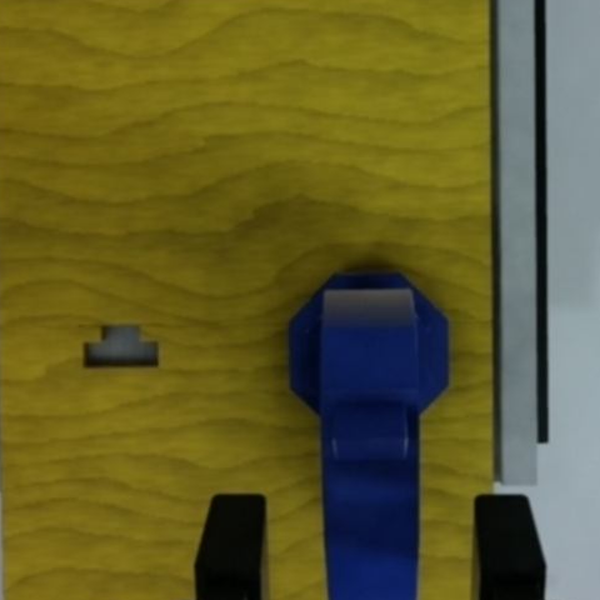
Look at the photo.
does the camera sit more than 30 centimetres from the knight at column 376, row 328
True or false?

false

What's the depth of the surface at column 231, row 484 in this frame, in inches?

about 8.8 inches

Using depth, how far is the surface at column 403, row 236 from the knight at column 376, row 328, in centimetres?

about 5.5 centimetres

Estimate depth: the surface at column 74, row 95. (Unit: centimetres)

about 21.7 centimetres

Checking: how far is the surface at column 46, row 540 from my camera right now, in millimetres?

about 226 millimetres

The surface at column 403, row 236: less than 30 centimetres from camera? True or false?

true

